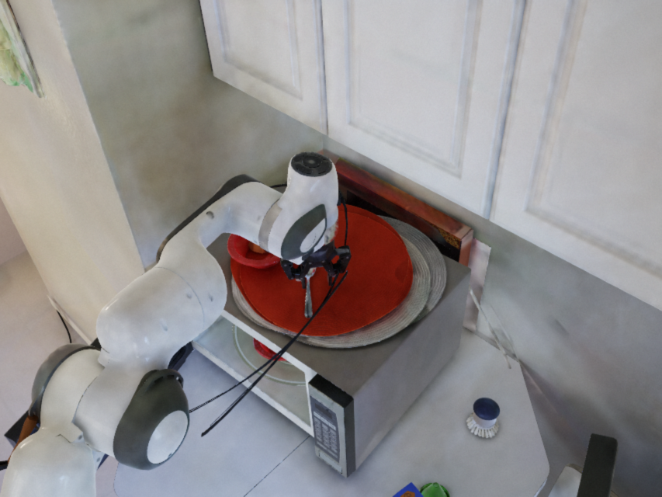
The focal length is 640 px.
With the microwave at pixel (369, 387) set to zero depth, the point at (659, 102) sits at -0.55 m.
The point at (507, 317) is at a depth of 1.55 m.
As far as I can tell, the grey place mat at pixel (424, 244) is 1.47 m from the camera.
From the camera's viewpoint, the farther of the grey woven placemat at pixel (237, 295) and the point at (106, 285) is the point at (106, 285).
